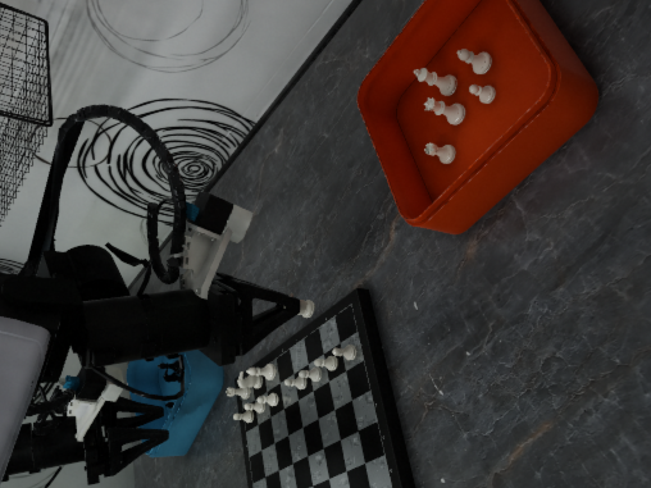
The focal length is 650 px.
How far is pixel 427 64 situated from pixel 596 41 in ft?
0.626

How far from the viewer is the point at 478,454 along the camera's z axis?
1.788 feet

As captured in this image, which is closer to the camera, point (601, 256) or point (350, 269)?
point (601, 256)

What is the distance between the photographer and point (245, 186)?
96.3cm

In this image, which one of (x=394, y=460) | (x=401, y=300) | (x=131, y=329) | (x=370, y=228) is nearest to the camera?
(x=131, y=329)

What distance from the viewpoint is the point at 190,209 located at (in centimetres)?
58.0

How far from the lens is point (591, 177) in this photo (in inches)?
19.50

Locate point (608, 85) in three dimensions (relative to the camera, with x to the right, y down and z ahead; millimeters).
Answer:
(218, -123, 495)

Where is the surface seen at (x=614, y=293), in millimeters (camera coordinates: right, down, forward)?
(212, 37, 466)

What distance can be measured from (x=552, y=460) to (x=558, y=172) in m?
0.228

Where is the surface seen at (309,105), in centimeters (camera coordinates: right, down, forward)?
(-2.1, -18.0, 84.9)

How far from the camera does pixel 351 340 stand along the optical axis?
680 mm

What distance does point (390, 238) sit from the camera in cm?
68.0

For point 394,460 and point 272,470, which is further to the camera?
point 272,470

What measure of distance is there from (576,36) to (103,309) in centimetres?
44.9

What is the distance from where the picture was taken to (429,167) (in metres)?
0.639

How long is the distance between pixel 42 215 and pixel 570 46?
49.7 centimetres

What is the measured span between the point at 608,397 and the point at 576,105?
0.715 ft

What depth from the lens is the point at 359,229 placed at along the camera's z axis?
0.725 meters

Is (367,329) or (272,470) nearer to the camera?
(367,329)

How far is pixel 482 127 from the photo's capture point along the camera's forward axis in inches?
23.22

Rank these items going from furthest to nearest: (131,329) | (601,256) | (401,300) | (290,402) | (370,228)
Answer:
(290,402)
(370,228)
(401,300)
(131,329)
(601,256)

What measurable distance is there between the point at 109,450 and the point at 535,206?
0.573 meters
